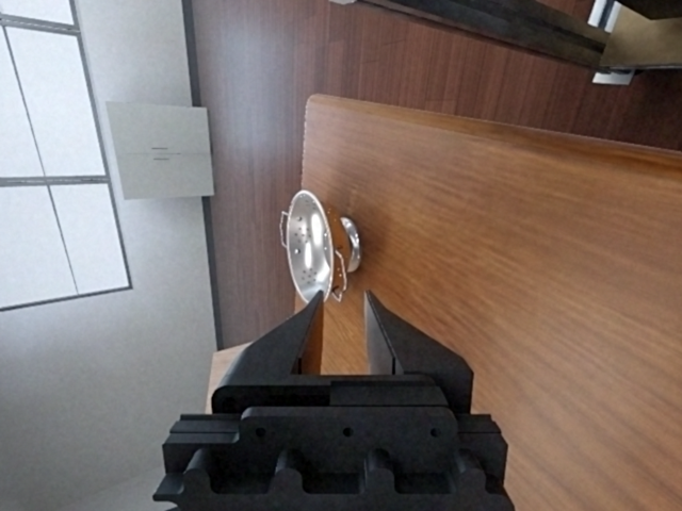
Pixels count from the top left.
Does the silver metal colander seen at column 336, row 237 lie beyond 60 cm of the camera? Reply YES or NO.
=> NO
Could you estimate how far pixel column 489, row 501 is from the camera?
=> about 7.2 cm
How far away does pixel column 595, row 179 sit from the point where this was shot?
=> about 12.7 cm
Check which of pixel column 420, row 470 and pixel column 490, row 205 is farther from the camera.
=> pixel column 490, row 205
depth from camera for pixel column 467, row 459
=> about 7.3 cm
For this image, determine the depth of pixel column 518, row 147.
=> about 15.1 cm
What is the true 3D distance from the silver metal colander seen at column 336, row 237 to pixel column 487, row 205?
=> about 10.7 cm
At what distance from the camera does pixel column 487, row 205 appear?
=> about 16.8 cm
